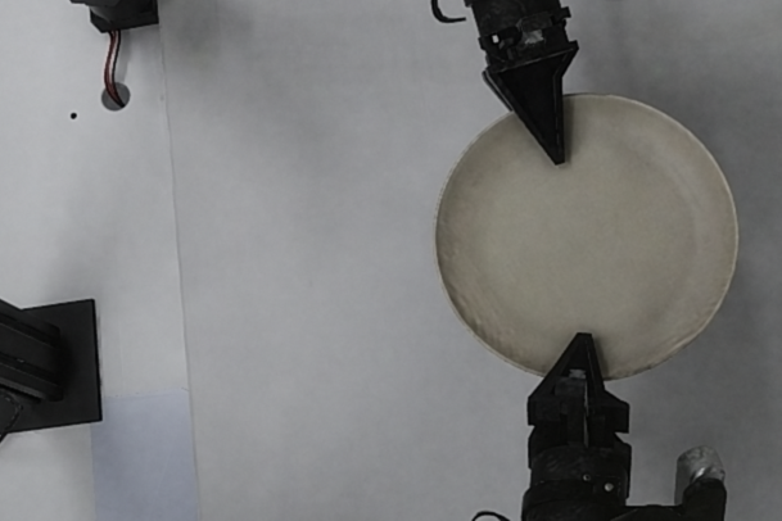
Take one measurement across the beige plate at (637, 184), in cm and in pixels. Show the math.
Actual size ≈ 19.7 cm
Edge pixels: (432, 223), (738, 248)
Size in the image = √((738 − 432)² + (248 − 223)²) = 307 px
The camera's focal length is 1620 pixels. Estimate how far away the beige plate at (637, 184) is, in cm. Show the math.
Depth = focal length × actual size / size in the image = 1620 × 19.7 / 307 = 104.0 cm
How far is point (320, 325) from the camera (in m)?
1.239
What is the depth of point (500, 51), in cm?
109.6
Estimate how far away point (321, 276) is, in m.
1.249
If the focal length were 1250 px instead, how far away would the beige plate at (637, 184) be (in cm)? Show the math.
Depth = focal length × actual size / size in the image = 1250 × 19.7 / 307 = 80.2 cm
